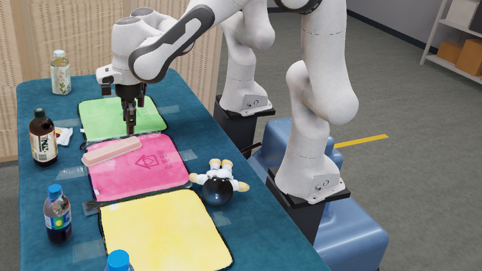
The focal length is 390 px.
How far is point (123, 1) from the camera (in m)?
2.032
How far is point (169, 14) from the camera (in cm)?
214.3
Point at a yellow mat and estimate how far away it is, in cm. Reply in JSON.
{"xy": [134, 225], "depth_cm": 104.5}
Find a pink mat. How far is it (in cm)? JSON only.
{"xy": [163, 159], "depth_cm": 130.4}
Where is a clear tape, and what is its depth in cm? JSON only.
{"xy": [81, 254], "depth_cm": 95.4}
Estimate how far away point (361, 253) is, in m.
1.527
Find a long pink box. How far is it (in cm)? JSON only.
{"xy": [119, 146], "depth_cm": 130.0}
